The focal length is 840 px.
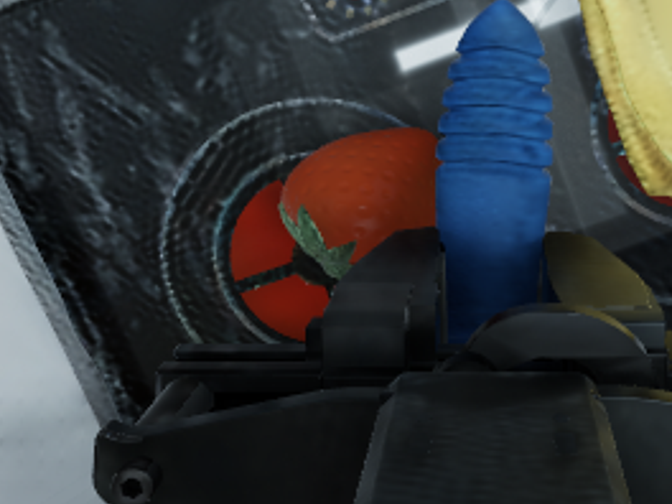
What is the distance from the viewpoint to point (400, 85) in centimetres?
22.5

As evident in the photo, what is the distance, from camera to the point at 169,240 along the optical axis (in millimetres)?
251

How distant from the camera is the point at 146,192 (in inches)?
9.75

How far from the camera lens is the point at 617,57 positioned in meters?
0.207

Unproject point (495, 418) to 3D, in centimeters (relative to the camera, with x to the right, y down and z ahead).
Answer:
(1.9, 1.9, 9.8)

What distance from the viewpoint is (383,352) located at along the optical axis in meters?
0.122

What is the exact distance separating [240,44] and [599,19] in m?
0.097

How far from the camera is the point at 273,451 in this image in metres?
0.113

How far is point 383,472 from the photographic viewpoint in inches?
3.55

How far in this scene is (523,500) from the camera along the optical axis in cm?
8.3

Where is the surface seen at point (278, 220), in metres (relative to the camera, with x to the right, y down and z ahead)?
(-0.015, -0.010, 0.243)

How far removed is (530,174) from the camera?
0.155m

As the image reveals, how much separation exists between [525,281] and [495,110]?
34mm

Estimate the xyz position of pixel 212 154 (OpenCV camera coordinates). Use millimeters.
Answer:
(-33, -28, 241)
